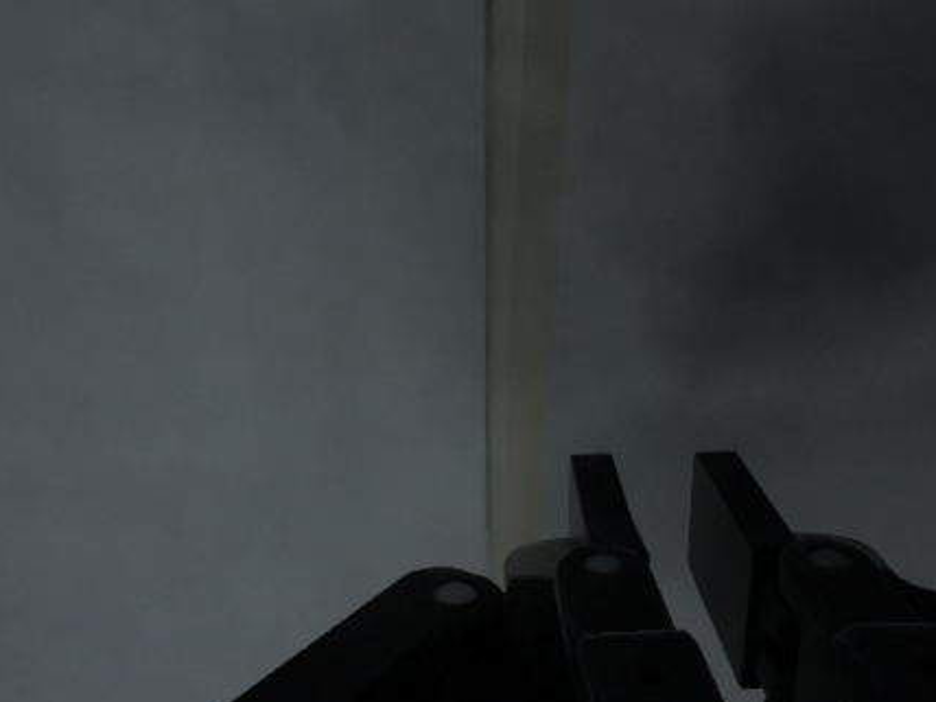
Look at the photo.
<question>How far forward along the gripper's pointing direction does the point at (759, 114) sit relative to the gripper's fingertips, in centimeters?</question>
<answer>4.1 cm</answer>
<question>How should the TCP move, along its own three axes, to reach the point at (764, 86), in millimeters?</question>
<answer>26 mm to the right / 65 mm up / 41 mm forward</answer>
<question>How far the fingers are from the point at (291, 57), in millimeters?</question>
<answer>101 mm</answer>
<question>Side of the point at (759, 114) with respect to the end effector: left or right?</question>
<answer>right</answer>
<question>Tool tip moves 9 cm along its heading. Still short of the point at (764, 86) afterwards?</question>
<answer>no</answer>
